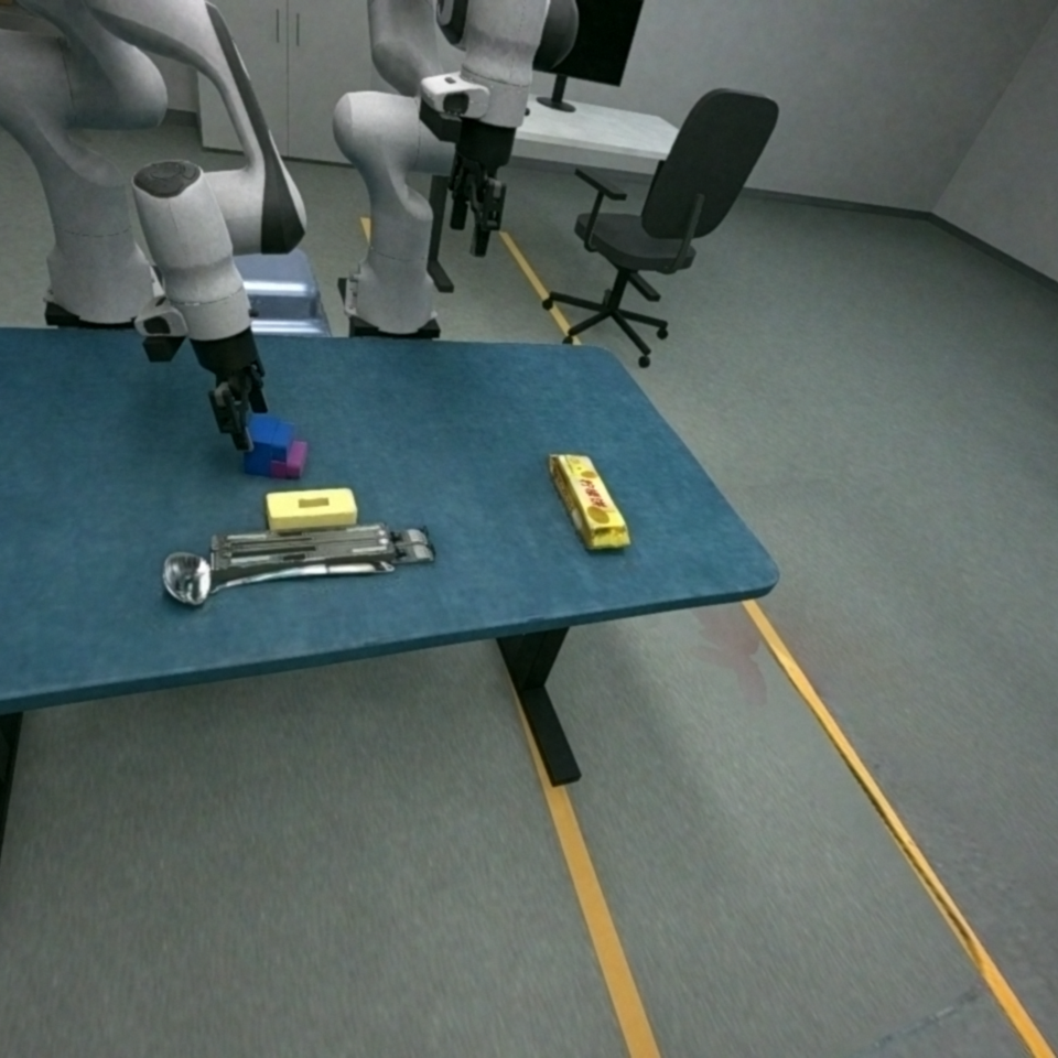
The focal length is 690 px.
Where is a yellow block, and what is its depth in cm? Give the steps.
Position in the image: (316, 507)
Edges: (266, 511), (355, 505)
Span in pixels = √((355 - 266)² + (511 - 505)²) = 89 px
Physical span ≈ 11.4 cm
Depth = focal length · physical span / span in pixels = 690 · 11.4 / 89 = 88.4 cm
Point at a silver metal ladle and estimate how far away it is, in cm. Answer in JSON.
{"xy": [177, 567], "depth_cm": 81.6}
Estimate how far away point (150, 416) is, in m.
1.023
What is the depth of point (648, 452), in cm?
125.8
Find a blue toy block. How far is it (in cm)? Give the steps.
Position in the image: (261, 430)
Edges: (263, 475), (273, 416)
Span in pixels = √((273 - 263)² + (475 - 416)²) = 60 px
Physical span ≈ 8.6 cm
Depth = focal length · physical span / span in pixels = 690 · 8.6 / 60 = 98.9 cm
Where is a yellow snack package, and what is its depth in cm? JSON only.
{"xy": [585, 511], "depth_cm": 101.8}
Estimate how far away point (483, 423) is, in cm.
120.4
